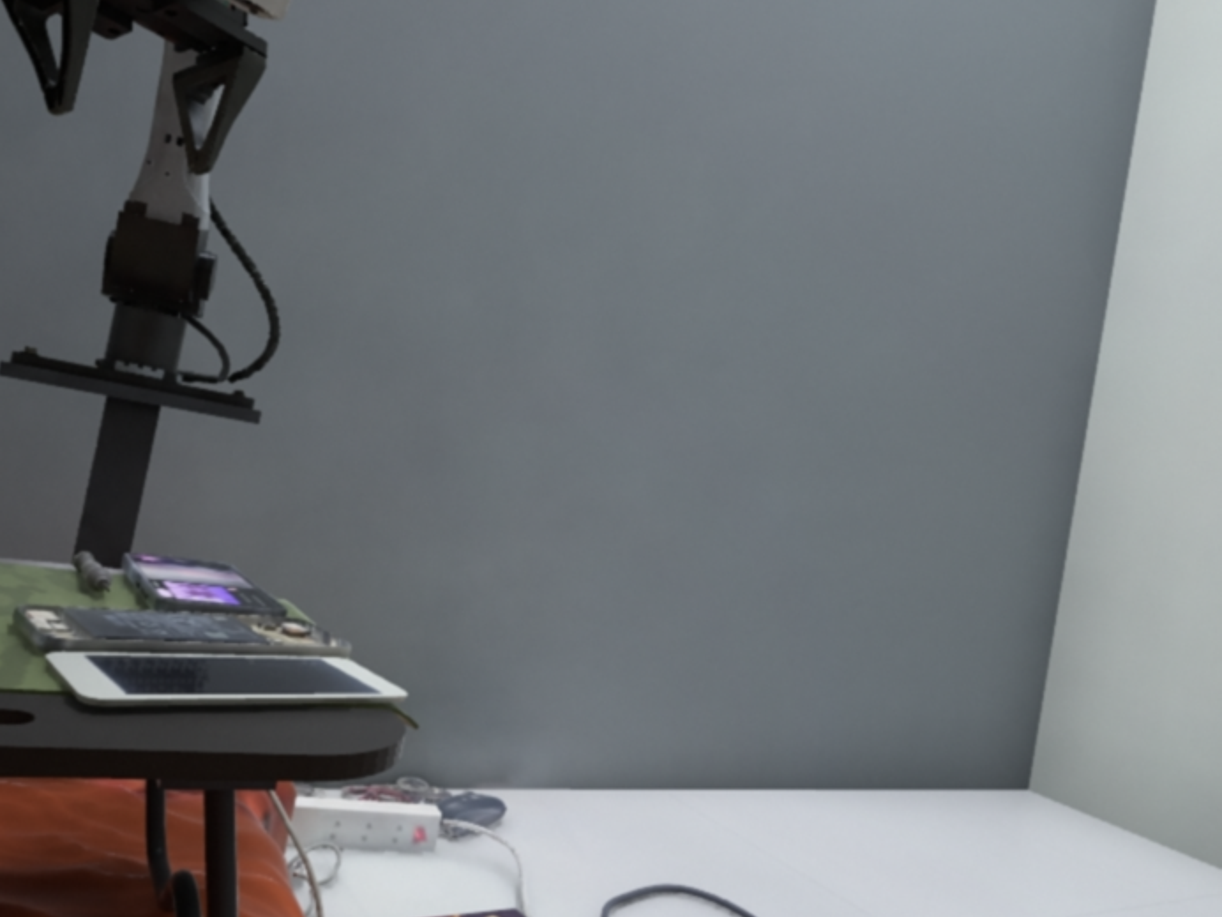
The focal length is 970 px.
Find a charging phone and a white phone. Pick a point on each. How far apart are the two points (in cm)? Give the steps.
Charging phone: at (165, 580), depth ≈ 63.5 cm
White phone: at (285, 679), depth ≈ 47.6 cm
Difference across the image ≈ 12.3 cm
Depth difference = 63.5 - 47.6 = 15.9 cm
Straight-line distance = sqrt(difference across the image^2 + depth difference^2) = sqrt(12.3^2 + 15.9^2) = 20.1 cm
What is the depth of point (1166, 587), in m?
1.770
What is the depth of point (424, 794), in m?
1.244
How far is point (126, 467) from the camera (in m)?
0.848
